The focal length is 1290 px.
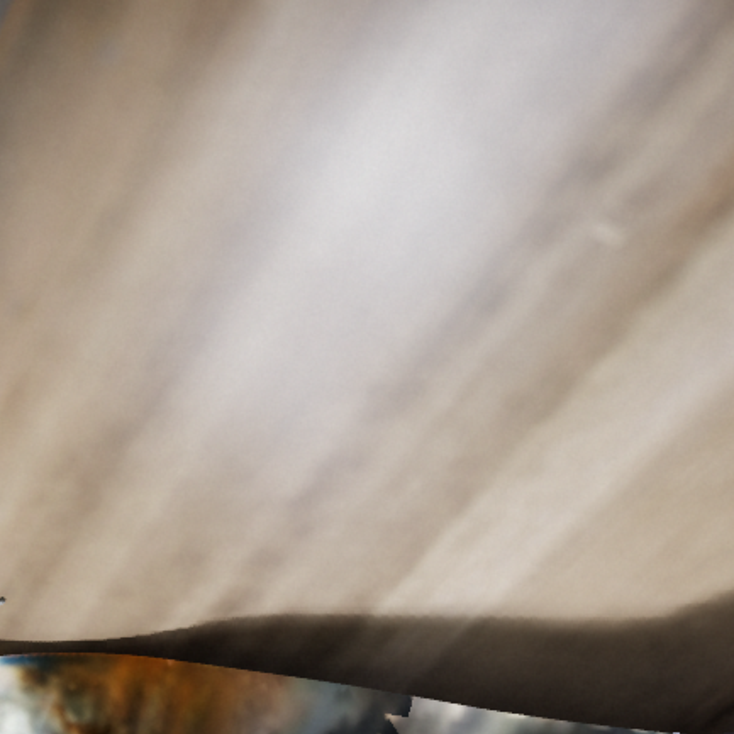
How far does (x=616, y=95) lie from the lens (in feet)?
0.342

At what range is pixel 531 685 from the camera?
16.1cm

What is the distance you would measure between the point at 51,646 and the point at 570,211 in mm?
86

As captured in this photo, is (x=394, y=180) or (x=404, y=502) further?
(x=404, y=502)

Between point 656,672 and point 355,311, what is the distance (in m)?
0.067

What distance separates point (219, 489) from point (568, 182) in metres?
0.052

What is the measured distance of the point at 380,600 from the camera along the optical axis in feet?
0.493

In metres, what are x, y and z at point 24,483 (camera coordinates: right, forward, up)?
(-0.036, 0.139, -0.012)

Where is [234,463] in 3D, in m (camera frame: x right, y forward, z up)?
(-0.014, 0.135, -0.010)

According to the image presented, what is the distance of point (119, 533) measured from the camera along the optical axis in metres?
0.143

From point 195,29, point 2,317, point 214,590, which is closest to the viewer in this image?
point 195,29

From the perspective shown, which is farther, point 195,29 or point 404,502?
point 404,502

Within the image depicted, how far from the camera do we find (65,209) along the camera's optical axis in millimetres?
114

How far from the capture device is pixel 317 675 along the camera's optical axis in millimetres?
160

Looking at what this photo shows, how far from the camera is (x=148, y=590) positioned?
15.0cm

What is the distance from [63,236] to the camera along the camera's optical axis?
4.58 inches

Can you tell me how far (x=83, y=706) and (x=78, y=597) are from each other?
0.58 inches

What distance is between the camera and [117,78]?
0.105 m

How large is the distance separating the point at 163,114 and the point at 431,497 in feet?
0.171

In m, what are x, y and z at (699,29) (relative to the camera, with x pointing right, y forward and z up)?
(0.026, 0.100, 0.027)

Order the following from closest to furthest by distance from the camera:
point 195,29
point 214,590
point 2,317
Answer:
point 195,29, point 2,317, point 214,590
